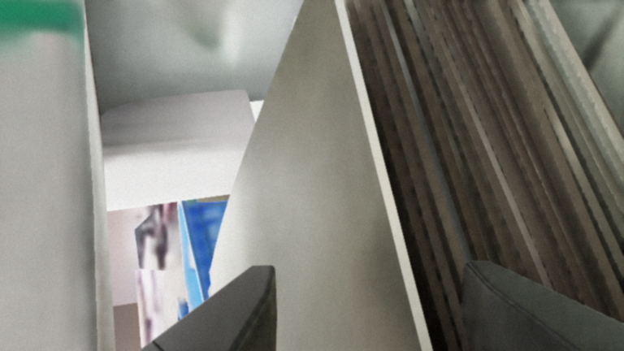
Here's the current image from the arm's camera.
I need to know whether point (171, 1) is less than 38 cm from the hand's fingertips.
Yes.
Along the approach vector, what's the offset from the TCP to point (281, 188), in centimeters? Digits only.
7.2
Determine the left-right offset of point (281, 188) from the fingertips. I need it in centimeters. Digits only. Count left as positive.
1.8
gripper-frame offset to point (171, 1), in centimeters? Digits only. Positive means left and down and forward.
7.3, -3.7, 21.0
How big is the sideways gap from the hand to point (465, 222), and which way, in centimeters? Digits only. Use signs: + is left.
-2.4
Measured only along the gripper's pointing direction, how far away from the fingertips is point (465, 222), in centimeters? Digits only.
2.8
